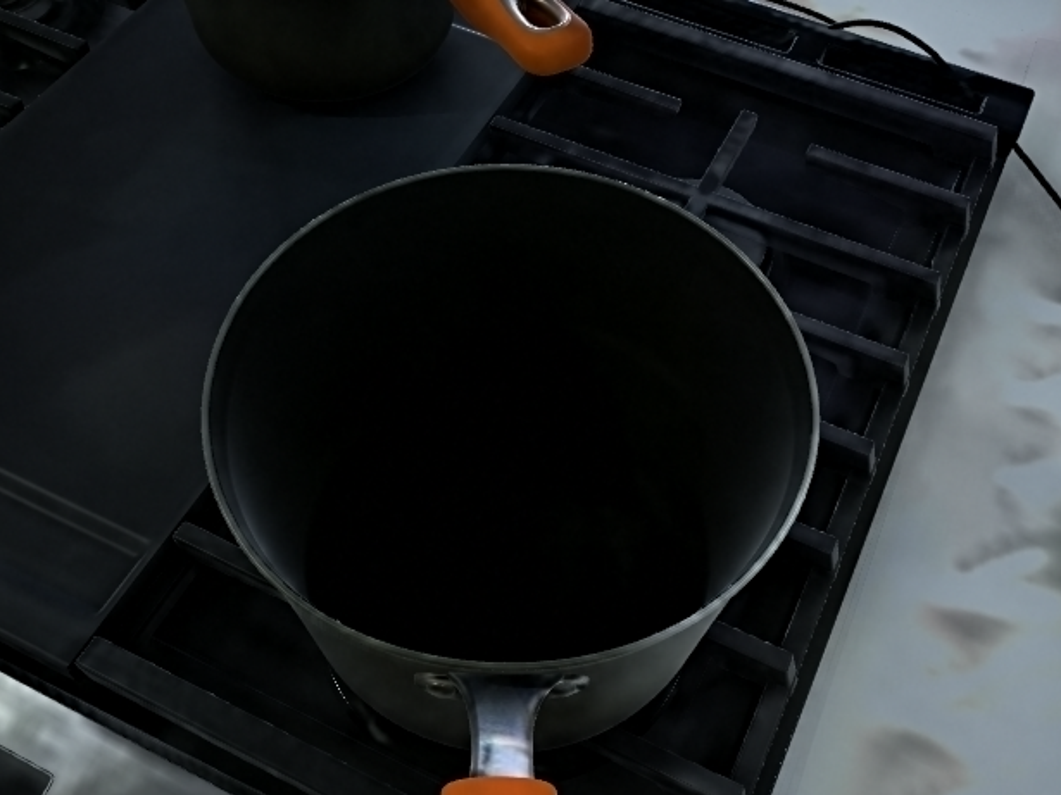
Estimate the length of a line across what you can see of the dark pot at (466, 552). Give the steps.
True span ≈ 16.8 cm
Edges: (202, 417), (684, 663)
Span in pixels = √((684 − 202)² + (663 − 417)²) = 541 px
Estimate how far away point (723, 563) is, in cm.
39.1
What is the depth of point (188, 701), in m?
0.403
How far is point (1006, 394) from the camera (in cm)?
53.2
